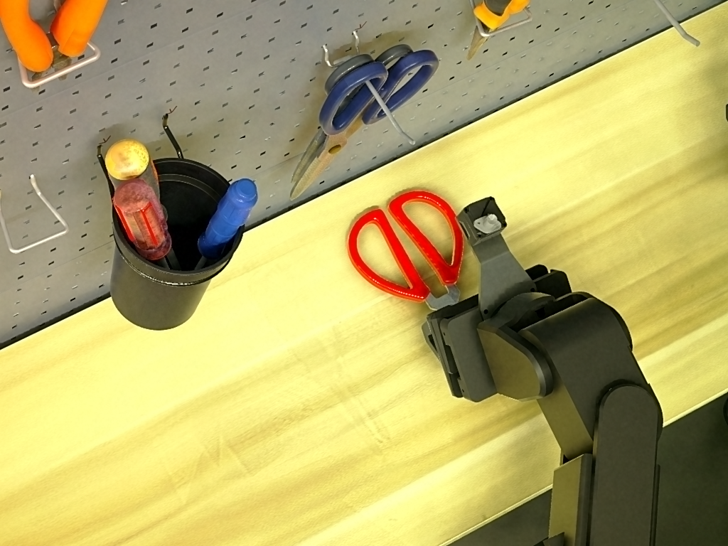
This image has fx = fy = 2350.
Is the point at [186, 381] or the red screwdriver at [136, 210] the nearer one? The red screwdriver at [136, 210].
the depth at the blue screwdriver at [238, 198]? No need to be exact. Approx. 5 feet.
At what distance from the camera does the point at [121, 248] appear? No need to be exact. Approx. 5 feet.
